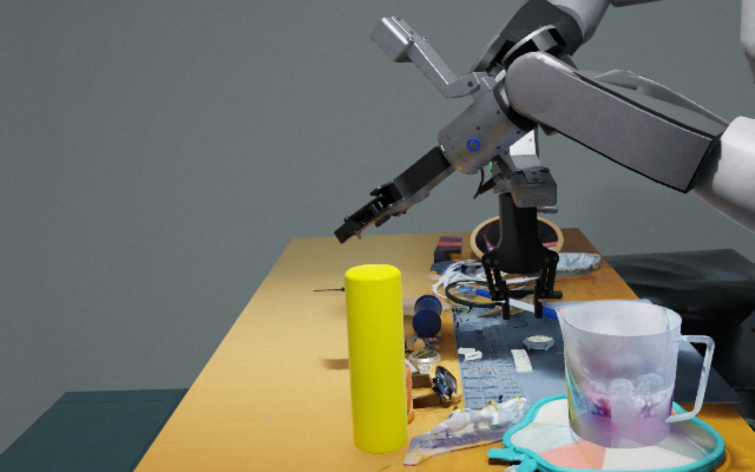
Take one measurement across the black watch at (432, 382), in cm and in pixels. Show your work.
Physical span ≈ 4.1 cm
Endpoints: (429, 368), (438, 405)
Span in the image = √((438 − 429)² + (405 − 368)²) = 38 px
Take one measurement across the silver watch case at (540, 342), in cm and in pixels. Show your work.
Physical span ≈ 3.8 cm
Endpoints: (522, 342), (554, 342)
Span in the image = 554 − 522 = 32 px
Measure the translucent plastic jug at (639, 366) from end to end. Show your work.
Physical span ≈ 13.6 cm
Endpoints: (632, 300), (648, 446)
Span in the image = √((648 − 632)² + (446 − 300)²) = 147 px
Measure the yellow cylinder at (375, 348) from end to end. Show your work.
Physical span ≈ 17.5 cm
Endpoints: (372, 264), (380, 455)
Span in the image = √((380 − 372)² + (455 − 264)²) = 191 px
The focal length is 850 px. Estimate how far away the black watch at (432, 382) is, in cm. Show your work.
Distance = focal length × physical span / span in the image = 850 × 4.1 / 38 = 91.7 cm
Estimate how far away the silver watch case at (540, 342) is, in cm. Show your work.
Distance = focal length × physical span / span in the image = 850 × 3.8 / 32 = 100.9 cm
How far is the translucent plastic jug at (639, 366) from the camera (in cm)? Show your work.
Distance = focal length × physical span / span in the image = 850 × 13.6 / 147 = 78.6 cm
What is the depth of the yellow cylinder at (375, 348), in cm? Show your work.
Distance = focal length × physical span / span in the image = 850 × 17.5 / 191 = 77.9 cm
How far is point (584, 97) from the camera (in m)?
0.73
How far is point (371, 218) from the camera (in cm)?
88.9
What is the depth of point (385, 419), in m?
0.78
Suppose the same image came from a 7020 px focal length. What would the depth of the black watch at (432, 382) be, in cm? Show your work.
Distance = focal length × physical span / span in the image = 7020 × 4.1 / 38 = 757.4 cm
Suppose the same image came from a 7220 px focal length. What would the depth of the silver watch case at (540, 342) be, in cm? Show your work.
Distance = focal length × physical span / span in the image = 7220 × 3.8 / 32 = 857.4 cm
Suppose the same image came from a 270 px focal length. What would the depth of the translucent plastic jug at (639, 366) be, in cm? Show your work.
Distance = focal length × physical span / span in the image = 270 × 13.6 / 147 = 25.0 cm
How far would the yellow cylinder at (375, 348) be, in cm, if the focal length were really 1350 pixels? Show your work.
Distance = focal length × physical span / span in the image = 1350 × 17.5 / 191 = 123.7 cm
